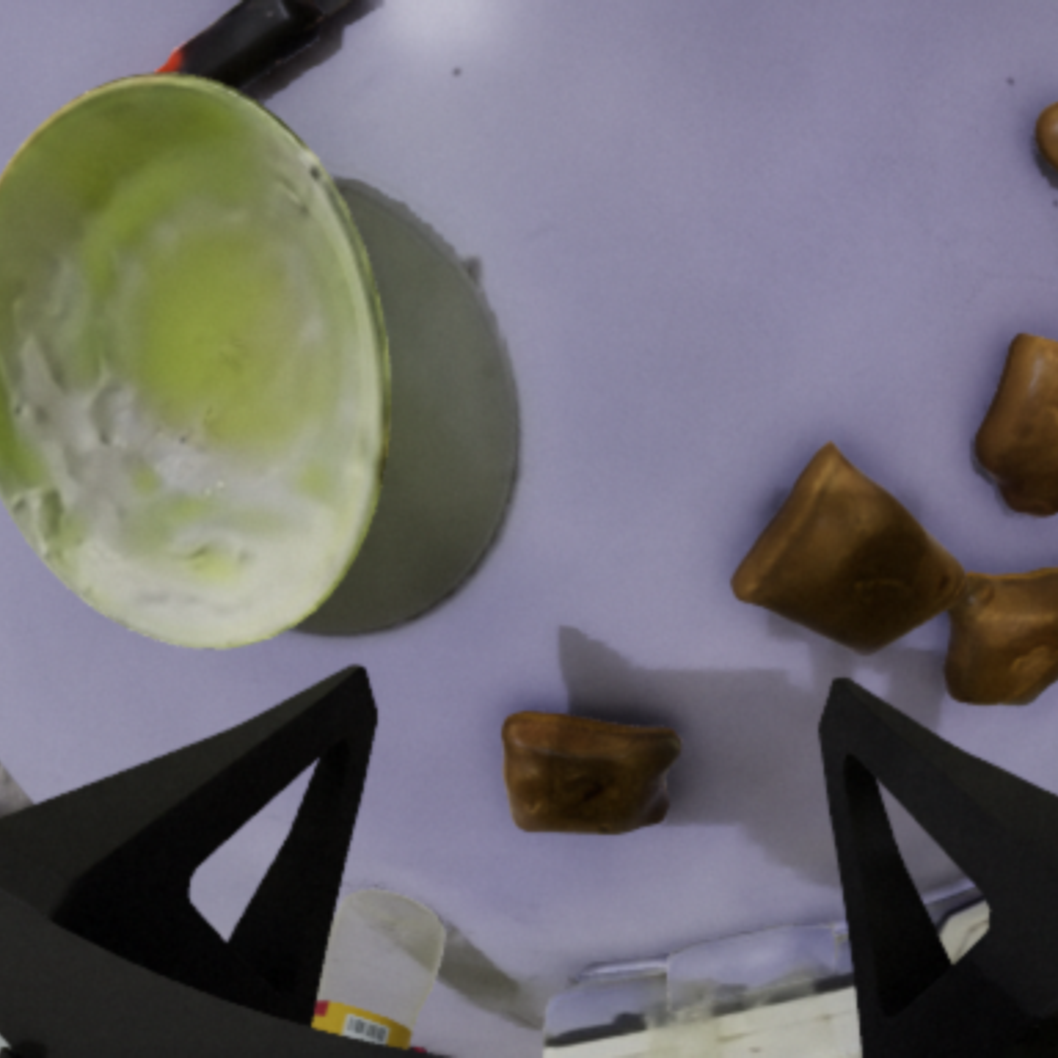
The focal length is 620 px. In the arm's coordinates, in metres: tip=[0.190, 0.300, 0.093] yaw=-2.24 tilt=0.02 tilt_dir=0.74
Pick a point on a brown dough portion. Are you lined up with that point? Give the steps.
Brown dough portion: pixel (1031, 431)
Going straight down, the gripper lands at: (610, 505)
Gap right in the image ≈ 0.126 m
Gap up in the image ≈ 0.039 m
Image right, in the arm's axes = (cos(yaw), sin(yaw)) = (cos(-2.24), sin(-2.24)) = (-0.620, -0.784)
Image up, in the arm's axes = (-sin(yaw), cos(yaw)) = (0.784, -0.620)
Move = gap right * image right + gap up * image up = 0.126 * (-0.620, -0.784) + 0.039 * (0.784, -0.620) = (-0.048, -0.123) m
New position = tip + move = (0.190, 0.300) + (-0.048, -0.123) = (0.142, 0.177) m
Distance to move = sqrt((-0.048)^2 + (-0.123)^2) = 0.132 m
Lined up (within 0.02 m)? 0.132 >= 0.02, so no
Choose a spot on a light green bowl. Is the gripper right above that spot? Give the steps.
Light green bowl: pixel (219, 387)
Going straight down, the gripper lands at: (610, 505)
Gap right in the image ≈ -0.127 m
Gap up in the image ≈ 0.043 m
Image right, in the arm's axes = (cos(yaw), sin(yaw)) = (cos(-2.24), sin(-2.24)) = (-0.620, -0.784)
Image up, in the arm's axes = (-sin(yaw), cos(yaw)) = (0.784, -0.620)
Move = gap right * image right + gap up * image up = -0.127 * (-0.620, -0.784) + 0.043 * (0.784, -0.620) = (0.112, 0.073) m
New position = tip + move = (0.190, 0.300) + (0.112, 0.073) = (0.302, 0.373) m
Distance to move = sqrt(0.112^2 + 0.073^2) = 0.134 m
Lined up (within 0.02 m)? 0.134 >= 0.02, so no
